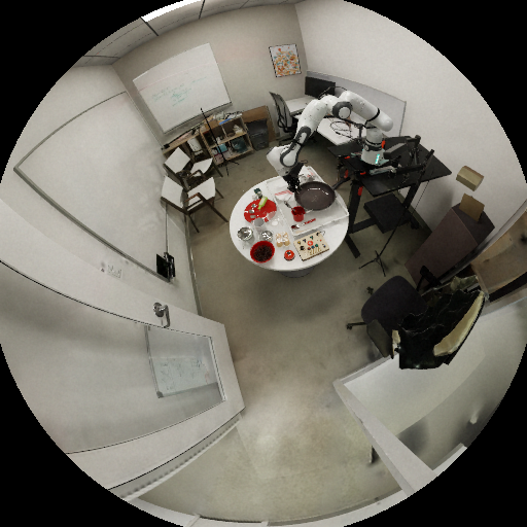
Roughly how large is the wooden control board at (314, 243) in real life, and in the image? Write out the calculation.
Real span ≈ 19.7 cm
Endpoints: (297, 252), (324, 239)
Apparent span = √((324 - 297)² + (252 - 239)²) = 30 px
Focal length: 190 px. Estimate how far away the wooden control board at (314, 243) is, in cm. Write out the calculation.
Depth = focal length × real span / apparent span = 190 × 19.7 / 30 = 124.8 cm
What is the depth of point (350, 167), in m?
1.12
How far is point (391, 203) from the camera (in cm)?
177.3
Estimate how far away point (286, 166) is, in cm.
92.4
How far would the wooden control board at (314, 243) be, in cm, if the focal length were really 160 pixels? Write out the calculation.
Depth = focal length × real span / apparent span = 160 × 19.7 / 30 = 105.1 cm
